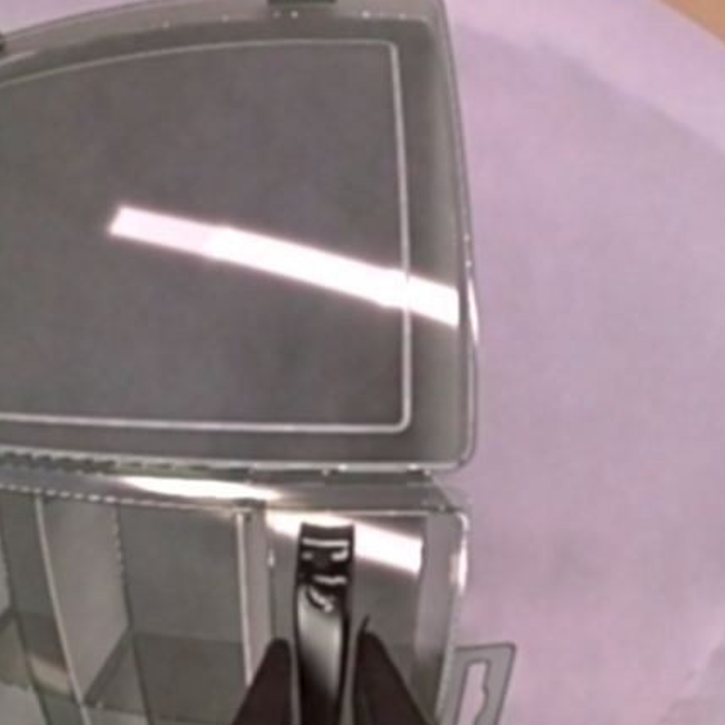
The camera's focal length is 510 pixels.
Operator: depth from camera for the nail clipper at (324, 664)
(A) 61mm
(B) 86mm
(C) 43mm
Robot: B
Operator: What's the 3D distance the spot at (313, 610) to the nail clipper at (324, 664)?
Robot: 12mm.
Operator: Tell me the distance between the spot at (312, 530) and the spot at (698, 2).
(A) 276mm
(B) 149mm
Robot: A
Operator: Depth reading at the spot at (313, 610)?
(A) 41mm
(B) 87mm
Robot: B
Operator: How far is the spot at (300, 632) from me, looking through this camera?
(A) 136mm
(B) 87mm
Robot: B
Operator: Camera-to-spot at (312, 530) range?
(A) 94mm
(B) 53mm
(C) 29mm
Robot: A
Operator: Tell me the distance between the camera and the spot at (698, 2).
(A) 358mm
(B) 241mm
(C) 162mm
Robot: C
